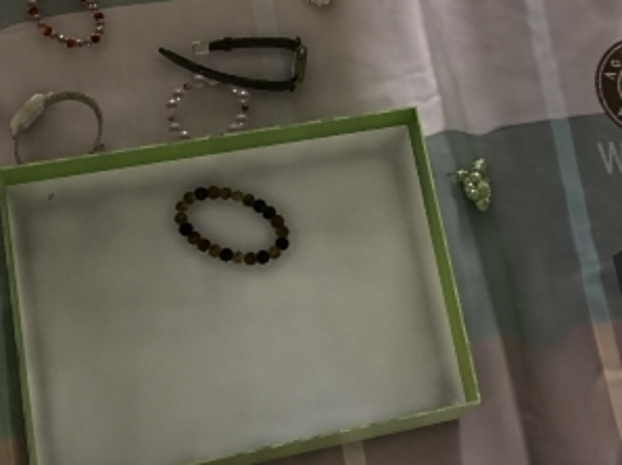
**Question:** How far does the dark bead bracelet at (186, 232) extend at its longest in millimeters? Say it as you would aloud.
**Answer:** Eighty-three millimetres.

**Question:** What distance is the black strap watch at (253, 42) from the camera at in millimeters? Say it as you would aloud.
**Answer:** Nine hundred sixty millimetres.

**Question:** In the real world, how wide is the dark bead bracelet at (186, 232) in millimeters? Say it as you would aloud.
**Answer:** Forty-nine millimetres.

